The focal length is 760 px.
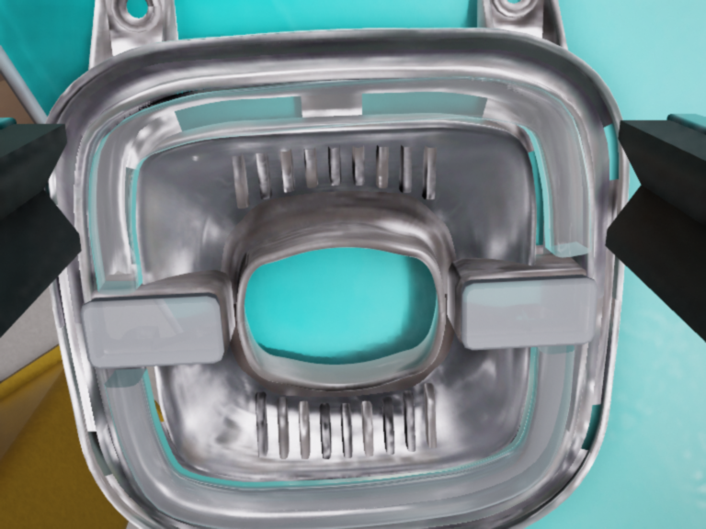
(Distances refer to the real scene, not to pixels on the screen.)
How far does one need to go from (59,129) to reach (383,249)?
2.80 inches

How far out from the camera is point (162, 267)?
0.548ft

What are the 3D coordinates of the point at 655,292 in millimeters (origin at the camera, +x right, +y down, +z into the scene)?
(41, 4, 103)

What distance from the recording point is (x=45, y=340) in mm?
951

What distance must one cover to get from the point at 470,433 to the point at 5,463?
0.66 m

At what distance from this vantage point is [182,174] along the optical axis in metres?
0.16

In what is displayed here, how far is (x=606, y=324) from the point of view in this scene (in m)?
0.17

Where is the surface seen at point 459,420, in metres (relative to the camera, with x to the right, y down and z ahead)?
(0.026, 0.037, 0.184)

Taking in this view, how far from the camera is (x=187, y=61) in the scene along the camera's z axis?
0.14 m

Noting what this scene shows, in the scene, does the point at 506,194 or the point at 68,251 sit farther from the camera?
the point at 506,194

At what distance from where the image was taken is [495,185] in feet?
0.54

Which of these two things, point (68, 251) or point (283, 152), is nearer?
point (68, 251)

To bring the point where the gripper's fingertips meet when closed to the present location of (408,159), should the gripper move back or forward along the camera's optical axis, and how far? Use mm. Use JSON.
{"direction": "forward", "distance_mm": 27}

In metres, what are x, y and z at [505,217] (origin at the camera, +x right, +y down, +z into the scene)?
(0.033, -0.010, 0.167)

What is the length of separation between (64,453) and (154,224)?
27.76 inches

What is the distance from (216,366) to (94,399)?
0.092ft

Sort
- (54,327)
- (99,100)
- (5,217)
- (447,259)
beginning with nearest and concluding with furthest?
(5,217)
(99,100)
(447,259)
(54,327)

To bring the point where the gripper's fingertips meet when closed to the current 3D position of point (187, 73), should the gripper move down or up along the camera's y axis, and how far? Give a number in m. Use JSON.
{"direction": "up", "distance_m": 0.020}

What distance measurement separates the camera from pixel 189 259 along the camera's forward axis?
17.0 centimetres

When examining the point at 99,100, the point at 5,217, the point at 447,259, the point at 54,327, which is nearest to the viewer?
the point at 5,217

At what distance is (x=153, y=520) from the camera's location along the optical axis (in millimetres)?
182

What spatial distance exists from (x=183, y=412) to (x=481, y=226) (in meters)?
0.08

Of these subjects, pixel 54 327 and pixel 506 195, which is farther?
pixel 54 327

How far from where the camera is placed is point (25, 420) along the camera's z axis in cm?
79.7

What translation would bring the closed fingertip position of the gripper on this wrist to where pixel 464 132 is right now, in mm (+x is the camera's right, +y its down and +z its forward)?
(24, -10, 25)

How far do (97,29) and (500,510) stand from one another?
5.41 inches

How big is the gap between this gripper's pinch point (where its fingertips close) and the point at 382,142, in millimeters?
29
